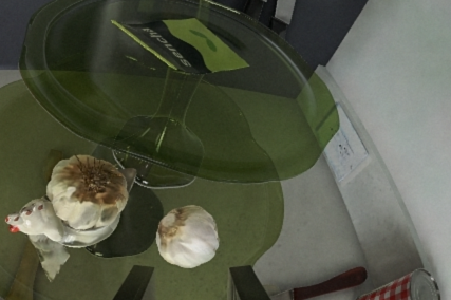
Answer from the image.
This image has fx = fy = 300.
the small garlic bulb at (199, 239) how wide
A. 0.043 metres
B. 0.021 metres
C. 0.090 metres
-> A
